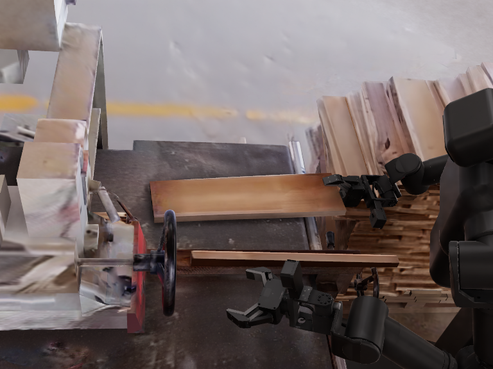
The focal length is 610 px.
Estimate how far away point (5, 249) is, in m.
1.206
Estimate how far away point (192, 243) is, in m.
1.580
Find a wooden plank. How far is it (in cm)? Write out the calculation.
Pixel: (277, 191)
Endpoints: (151, 201), (339, 194)
Apparent size = √((339 − 151)² + (201 − 194)²) = 188 px
Physical size ≈ 53.3 cm
Distance from the camera = focal length × physical size ÷ apparent size = 610 × 53.3 ÷ 188 = 172.9 cm
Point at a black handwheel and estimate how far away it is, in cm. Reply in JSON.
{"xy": [165, 268], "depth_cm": 119.3}
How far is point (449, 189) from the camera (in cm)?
127.0
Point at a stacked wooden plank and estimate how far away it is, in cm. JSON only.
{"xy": [371, 130], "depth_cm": 210.8}
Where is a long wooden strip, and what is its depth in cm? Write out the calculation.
Pixel: (215, 255)
Endpoints: (190, 258), (398, 260)
Apparent size = √((398 − 190)² + (260 − 258)²) = 208 px
Physical size ≈ 53.4 cm
Distance from the camera = focal length × physical size ÷ apparent size = 610 × 53.4 ÷ 208 = 156.6 cm
